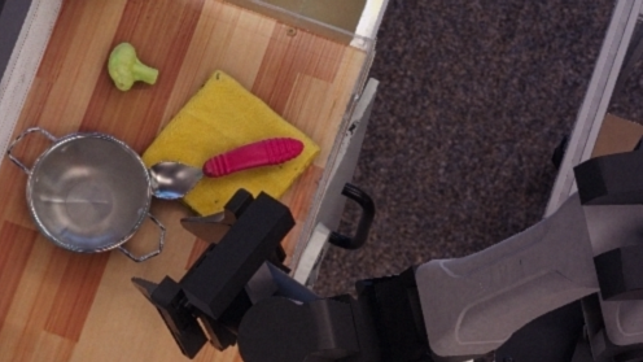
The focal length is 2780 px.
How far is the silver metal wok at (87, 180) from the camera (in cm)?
222.9
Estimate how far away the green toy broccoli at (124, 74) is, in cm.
228.9
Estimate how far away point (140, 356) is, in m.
2.16
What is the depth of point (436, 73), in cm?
276.2
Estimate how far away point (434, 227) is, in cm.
272.8
